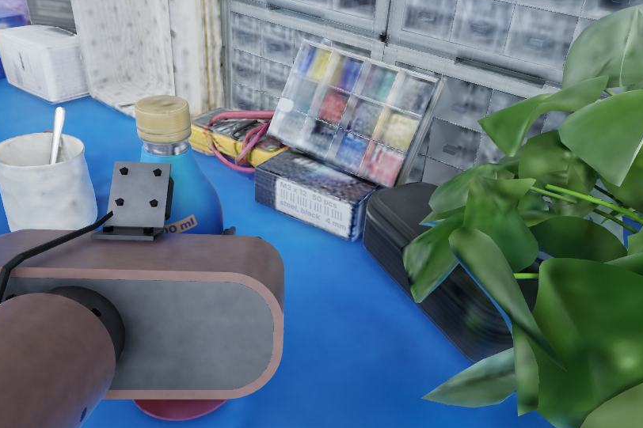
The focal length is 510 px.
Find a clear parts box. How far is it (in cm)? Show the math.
Location: (327, 125)
Endpoints: (334, 165), (375, 60)
Size in the image = sqrt((375 - 334)^2 + (165 - 60)^2) = 113 px
True size: about 13.0 cm
Depth = focal length * true size / size in the image = 510 * 13.0 / 113 = 58.7 cm
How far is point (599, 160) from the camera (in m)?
0.277
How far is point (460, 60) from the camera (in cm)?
56.8
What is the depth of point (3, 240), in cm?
22.0
